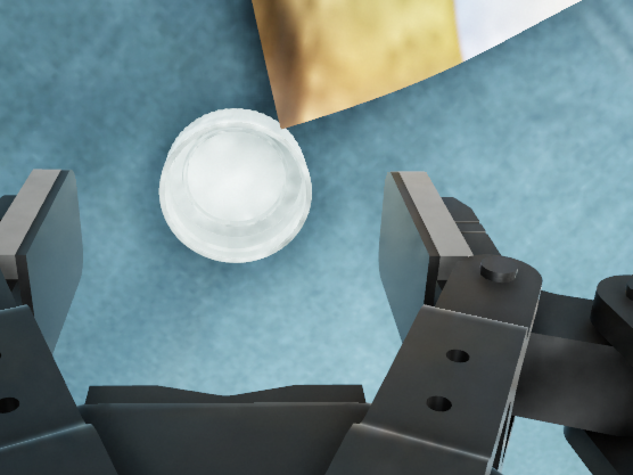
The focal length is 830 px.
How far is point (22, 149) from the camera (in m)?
0.19
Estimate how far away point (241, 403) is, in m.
0.09
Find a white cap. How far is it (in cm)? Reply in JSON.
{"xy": [227, 186], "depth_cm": 19.0}
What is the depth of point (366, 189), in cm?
19.3
